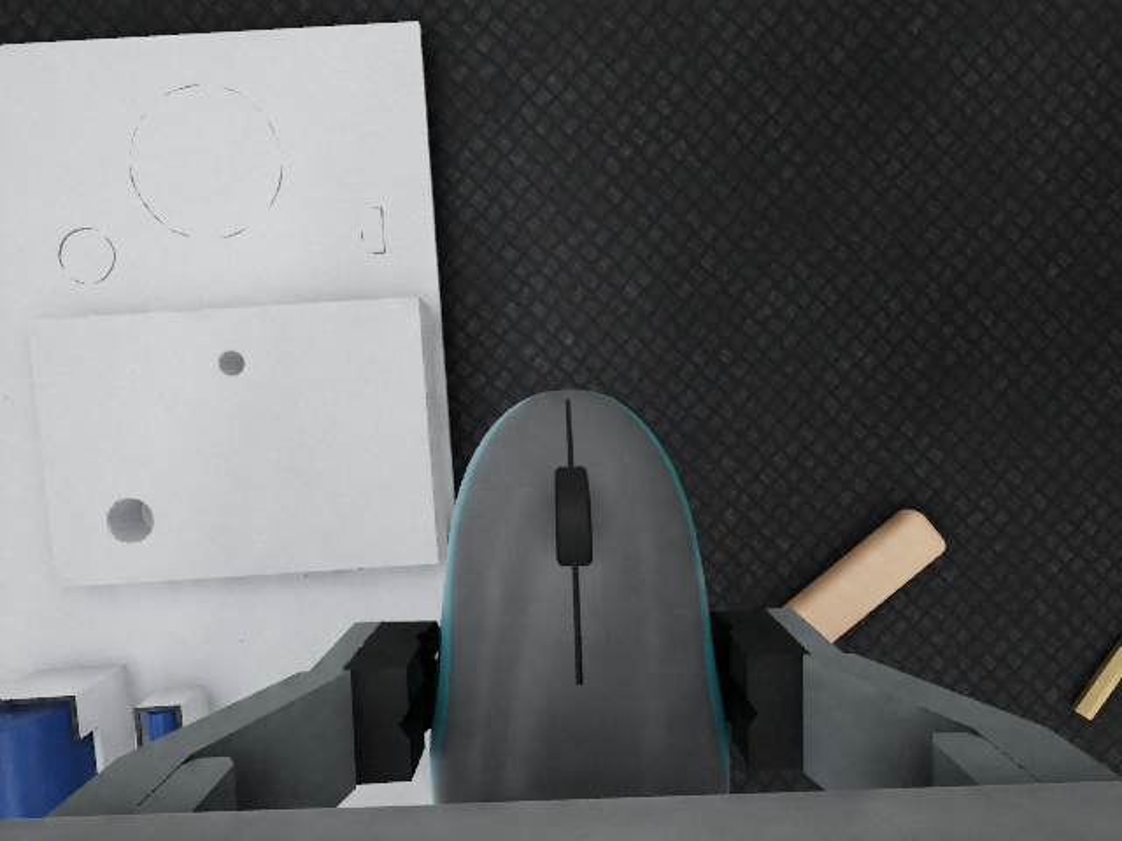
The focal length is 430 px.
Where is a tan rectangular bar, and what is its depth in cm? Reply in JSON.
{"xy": [887, 556], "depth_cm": 17.9}
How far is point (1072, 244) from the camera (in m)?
0.187
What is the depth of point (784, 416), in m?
0.188
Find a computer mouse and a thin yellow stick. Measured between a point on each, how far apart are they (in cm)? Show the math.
Computer mouse: pixel (614, 703), depth: about 5.9 cm
Thin yellow stick: pixel (1103, 682), depth: about 18.9 cm
Offset in the image plane: about 24.3 cm
Depth offset = 18.9 - 5.9 = 13.0 cm
Distance = sqrt(offset in the image plane^2 + depth offset^2) = sqrt(24.3^2 + 13.0^2) = 27.6 cm
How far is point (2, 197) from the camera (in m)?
0.175
